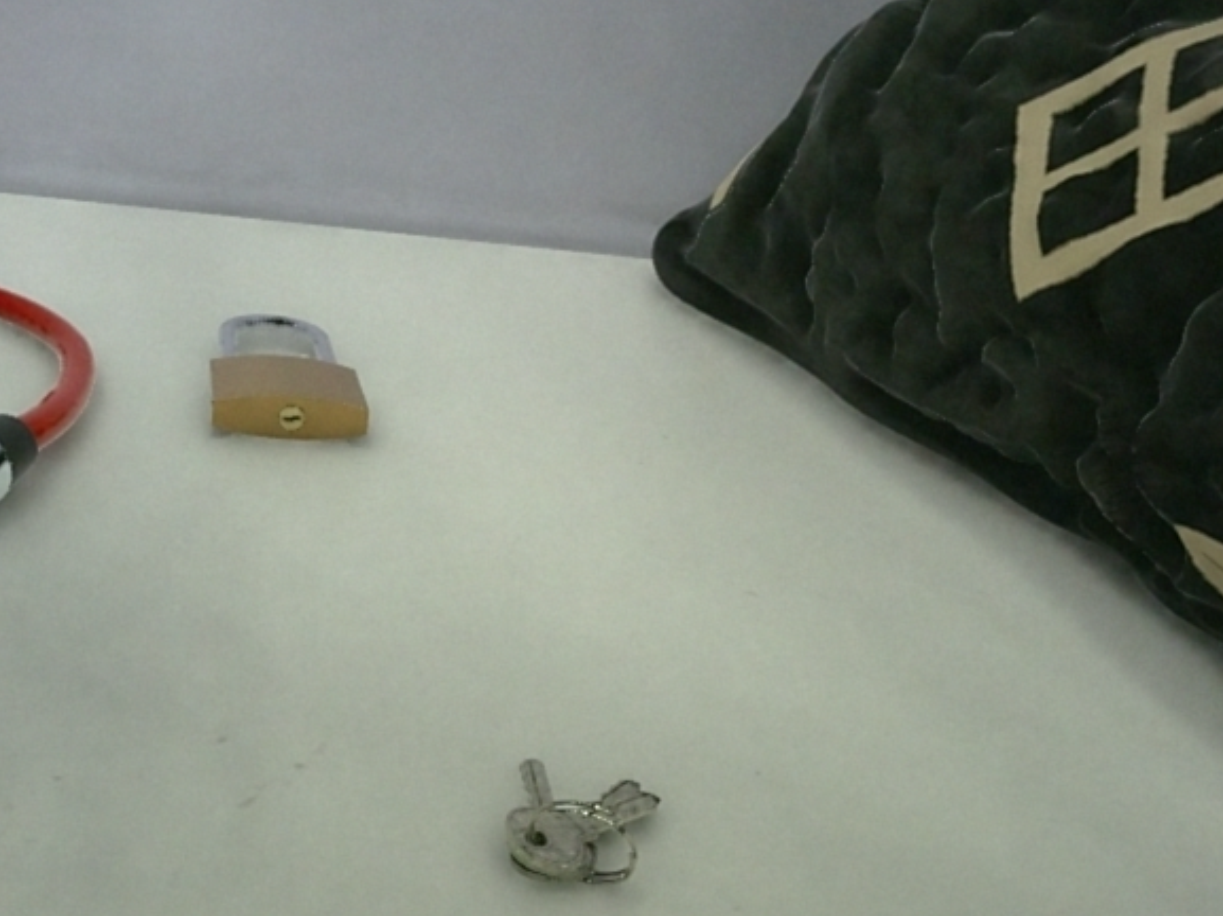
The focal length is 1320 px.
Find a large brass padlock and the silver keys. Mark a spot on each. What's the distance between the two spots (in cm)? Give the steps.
Large brass padlock: pixel (312, 412), depth ≈ 49.1 cm
Silver keys: pixel (564, 855), depth ≈ 29.1 cm
Difference in the image plane ≈ 15.0 cm
Depth difference = 49.1 - 29.1 = 20.0 cm
Total distance = sqrt(difference in the image plane^2 + depth difference^2) = sqrt(15.0^2 + 20.0^2) = 25.0 cm
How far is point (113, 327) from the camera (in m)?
0.575
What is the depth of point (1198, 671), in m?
0.443
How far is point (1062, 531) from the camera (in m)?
0.538
